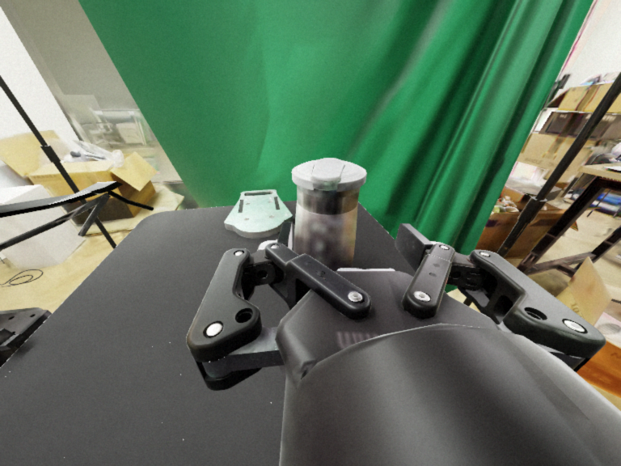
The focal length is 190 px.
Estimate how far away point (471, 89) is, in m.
0.491
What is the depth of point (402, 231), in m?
0.150
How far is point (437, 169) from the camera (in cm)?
60.4
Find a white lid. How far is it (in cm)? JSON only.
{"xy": [324, 171], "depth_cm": 20.5}
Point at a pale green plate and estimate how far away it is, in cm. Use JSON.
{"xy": [268, 210], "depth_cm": 59.2}
